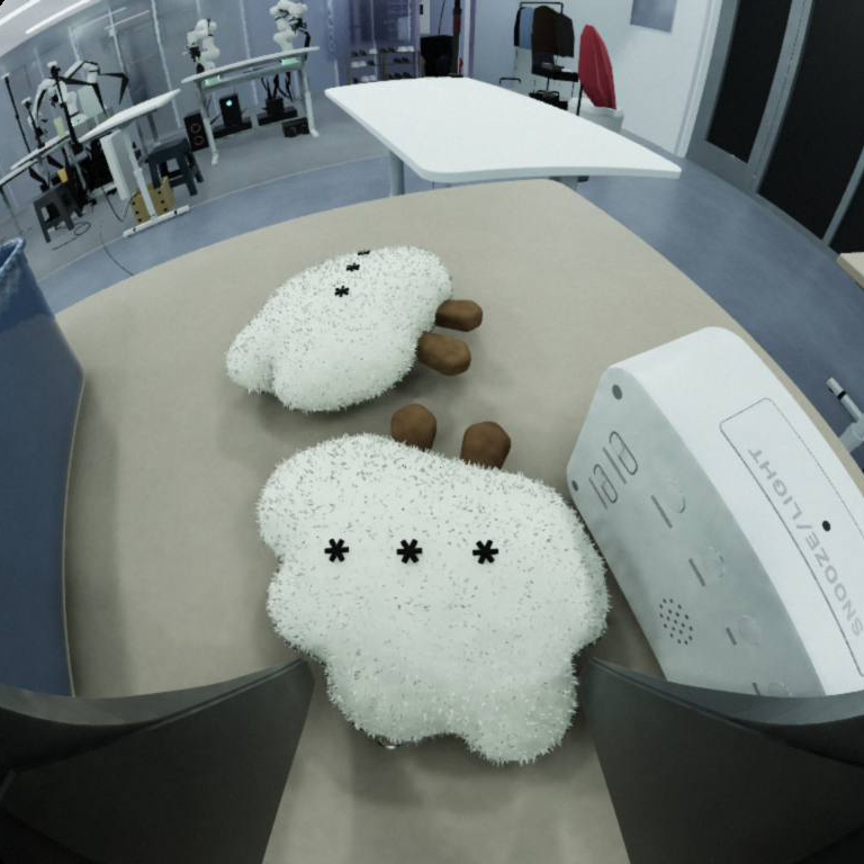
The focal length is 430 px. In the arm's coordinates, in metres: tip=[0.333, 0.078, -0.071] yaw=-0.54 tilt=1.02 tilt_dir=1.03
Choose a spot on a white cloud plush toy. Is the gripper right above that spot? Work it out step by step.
White cloud plush toy: pixel (435, 570)
Where the gripper would land: (445, 679)
Gap right in the image ≈ -0.003 m
Gap up in the image ≈ 0.023 m
Image right, in the arm's axes = (cos(yaw), sin(yaw)) = (cos(-0.54), sin(-0.54)) = (0.858, -0.514)
Image up, in the arm's axes = (-sin(yaw), cos(yaw)) = (0.514, 0.858)
Move = gap right × image right + gap up × image up = -0.003 × (0.858, -0.514) + 0.023 × (0.514, 0.858) = (0.009, 0.021) m
New position = tip + move = (0.333, 0.078) + (0.009, 0.021) = (0.342, 0.099) m
Distance to move = √(0.009² + 0.021²) = 0.023 m
Lined up (within 0.02 m)? 0.023 ≥ 0.02, so no
